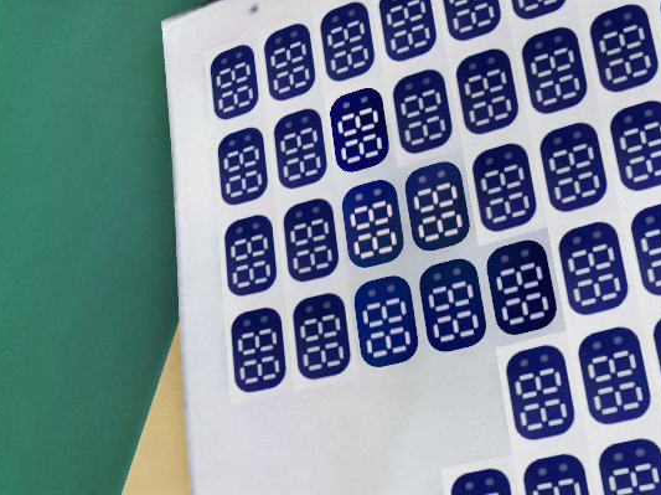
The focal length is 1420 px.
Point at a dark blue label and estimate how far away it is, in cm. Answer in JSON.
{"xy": [386, 321], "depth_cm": 30.3}
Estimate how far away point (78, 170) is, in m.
0.362
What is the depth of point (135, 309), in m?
0.340
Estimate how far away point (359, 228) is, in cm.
31.2
